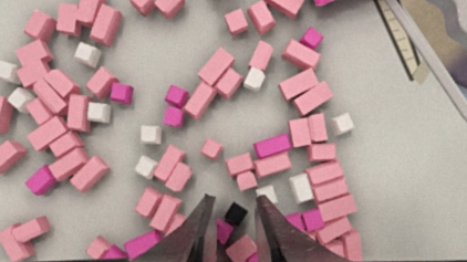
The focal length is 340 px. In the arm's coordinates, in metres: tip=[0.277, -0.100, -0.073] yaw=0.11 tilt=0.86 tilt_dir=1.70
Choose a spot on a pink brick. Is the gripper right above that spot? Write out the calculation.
Pink brick: at (201, 103)
Going straight down, the gripper lands at: (234, 188)
Error right in the picture ≈ -0.015 m
Error up in the picture ≈ 0.040 m
Picture right, in the arm's axes = (cos(yaw), sin(yaw)) = (cos(0.11), sin(0.11)) = (0.994, 0.110)
Picture up, in the arm's axes = (-sin(yaw), cos(yaw)) = (-0.110, 0.994)
Move = error right · picture right + error up · picture up = -0.015 · (0.994, 0.110) + 0.040 · (-0.110, 0.994) = (-0.019, 0.038) m
Target = tip + move = (0.277, -0.100) + (-0.019, 0.038) = (0.258, -0.062) m
Length of the move = √((-0.019)² + 0.038²) = 0.042 m
Lined up (within 0.02 m)? 0.042 ≥ 0.02, so no
